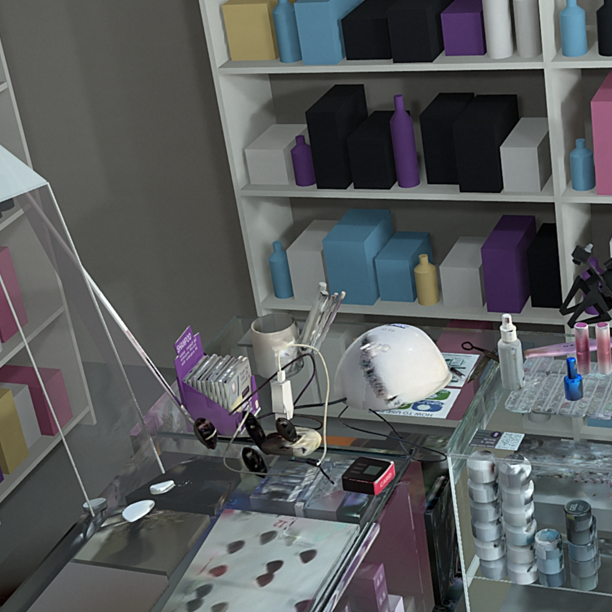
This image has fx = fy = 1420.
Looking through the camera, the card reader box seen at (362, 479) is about 2.40m away.
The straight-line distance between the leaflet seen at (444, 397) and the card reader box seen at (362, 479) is 0.33m.
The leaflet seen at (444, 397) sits 2.66m from the camera.
